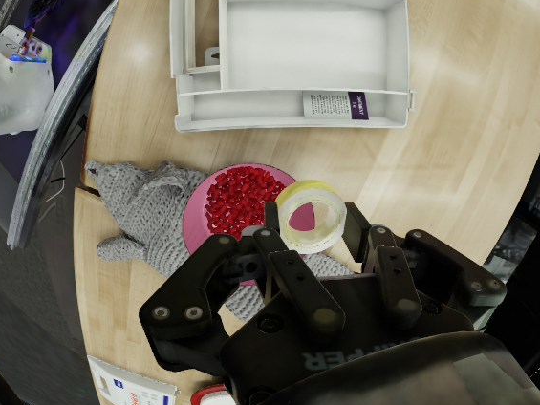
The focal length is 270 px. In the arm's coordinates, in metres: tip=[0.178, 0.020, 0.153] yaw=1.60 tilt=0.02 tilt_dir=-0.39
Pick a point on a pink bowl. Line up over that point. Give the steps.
Pink bowl: pixel (195, 218)
Spot straight below the gripper: (296, 181)
Offset right in the picture ≈ -0.094 m
Offset up in the picture ≈ -0.045 m
Picture right, in the arm's axes = (cos(yaw), sin(yaw)) = (cos(1.60), sin(1.60)) = (-0.029, 1.000)
Picture up, in the arm's axes = (-sin(yaw), cos(yaw)) = (-1.000, -0.029)
Move = offset right × picture right + offset up × picture up = -0.094 × (-0.029, 1.000) + (-0.045) × (-1.000, -0.029) = (0.048, -0.093) m
Target = tip + move = (0.178, 0.020) + (0.048, -0.093) = (0.226, -0.073) m
Distance to move = √(0.048² + (-0.093)²) = 0.105 m
Lined up to begin with (within 0.02 m)? 0.105 ≥ 0.02, so no
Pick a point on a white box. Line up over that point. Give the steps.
White box: pixel (310, 2)
Spot straight below the gripper: (296, 181)
Offset right in the picture ≈ 0.015 m
Offset up in the picture ≈ 0.163 m
Picture right, in the arm's axes = (cos(yaw), sin(yaw)) = (cos(1.60), sin(1.60)) = (-0.029, 1.000)
Picture up, in the arm's axes = (-sin(yaw), cos(yaw)) = (-1.000, -0.029)
Move = offset right × picture right + offset up × picture up = 0.015 × (-0.029, 1.000) + 0.163 × (-1.000, -0.029) = (-0.163, 0.010) m
Target = tip + move = (0.178, 0.020) + (-0.163, 0.010) = (0.015, 0.030) m
Distance to move = √((-0.163)² + 0.010²) = 0.163 m
Lined up to begin with (within 0.02 m)? 0.163 ≥ 0.02, so no
